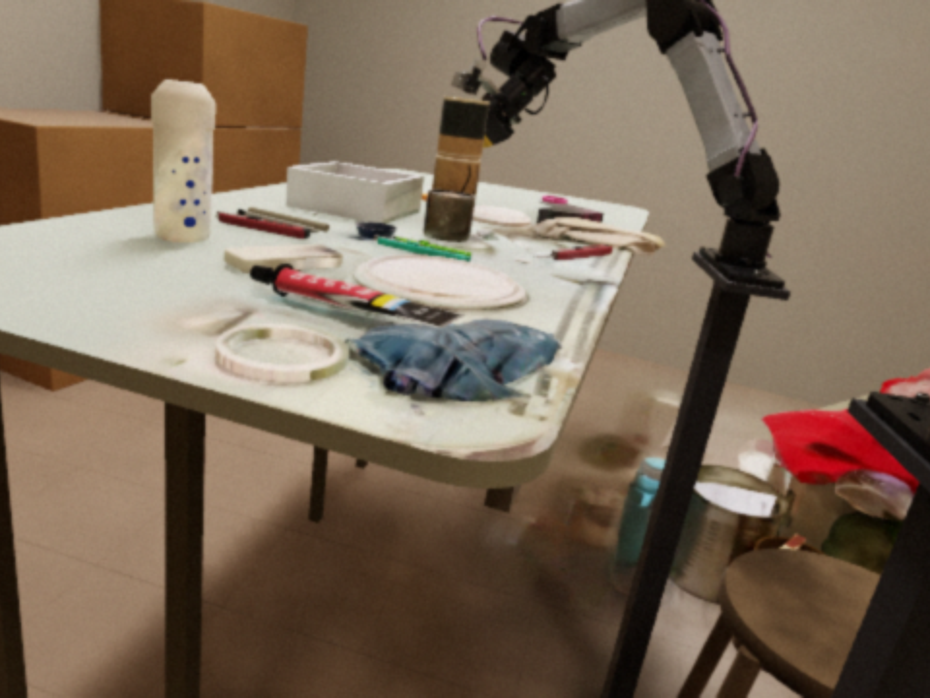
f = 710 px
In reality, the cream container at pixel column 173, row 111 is 62 mm wide.
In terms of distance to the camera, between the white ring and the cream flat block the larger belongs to the cream flat block.
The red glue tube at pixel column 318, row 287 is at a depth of 620 mm.
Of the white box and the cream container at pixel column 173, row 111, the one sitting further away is the white box.
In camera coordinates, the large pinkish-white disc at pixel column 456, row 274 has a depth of 775 mm.
